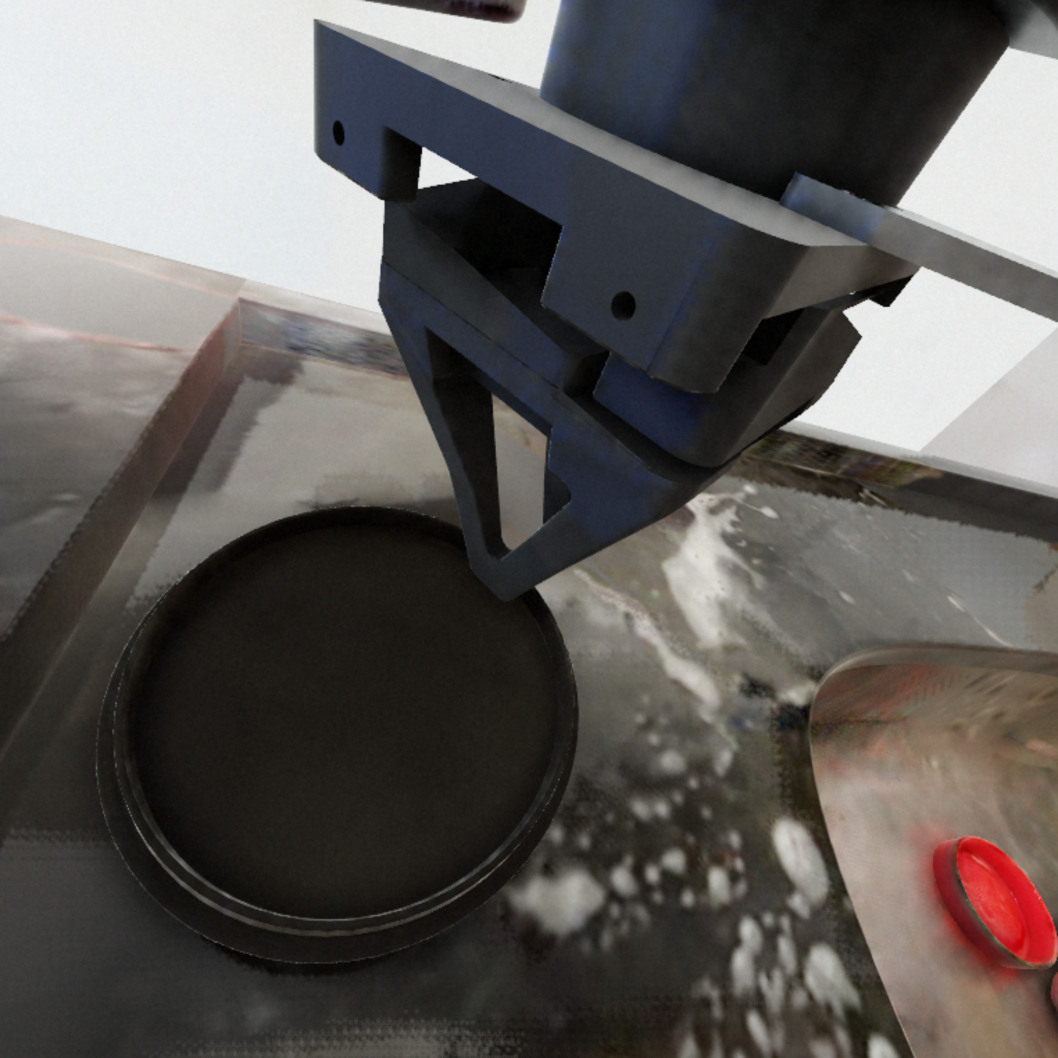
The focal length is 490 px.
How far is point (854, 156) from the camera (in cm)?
5.6
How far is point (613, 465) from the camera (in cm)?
6.7
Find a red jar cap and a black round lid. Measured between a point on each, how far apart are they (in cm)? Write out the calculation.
Red jar cap: pixel (989, 878), depth ~ 27.9 cm
Black round lid: pixel (242, 764), depth ~ 9.8 cm
Offset in the image plane ~ 35.6 cm
Depth offset = 27.9 - 9.8 = 18.1 cm
Straight-line distance = sqrt(offset in the image plane**2 + depth offset**2) = sqrt(35.6**2 + 18.1**2) = 39.9 cm
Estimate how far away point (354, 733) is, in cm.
11.0
